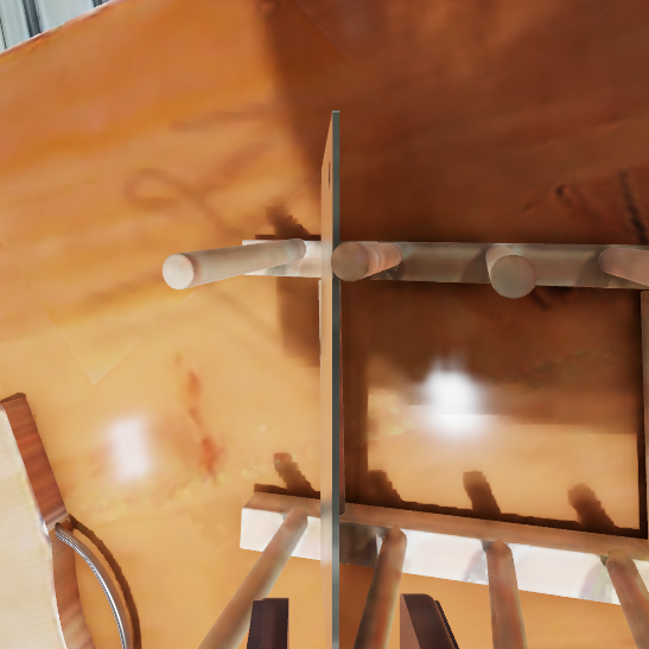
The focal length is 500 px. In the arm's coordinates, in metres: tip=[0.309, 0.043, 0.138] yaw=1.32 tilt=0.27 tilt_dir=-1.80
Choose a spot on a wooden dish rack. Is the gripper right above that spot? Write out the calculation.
Wooden dish rack: at (427, 536)
Going straight down, the gripper lands at: (395, 435)
Gap right in the image: about 0.014 m
Gap up in the image: about -0.035 m
Image right, in the arm's axes = (cos(yaw), sin(yaw)) = (cos(1.32), sin(1.32)) = (0.248, 0.969)
Image up, in the arm's axes = (-sin(yaw), cos(yaw)) = (-0.969, 0.248)
Move = gap right * image right + gap up * image up = 0.014 * (0.248, 0.969) + (-0.035) * (-0.969, 0.248) = (0.037, 0.005) m
Target = tip + move = (0.309, 0.043) + (0.037, 0.005) = (0.346, 0.048) m
Length of the move = sqrt(0.037^2 + 0.005^2) = 0.037 m
Lined up (within 0.02 m)? 0.037 >= 0.02, so no
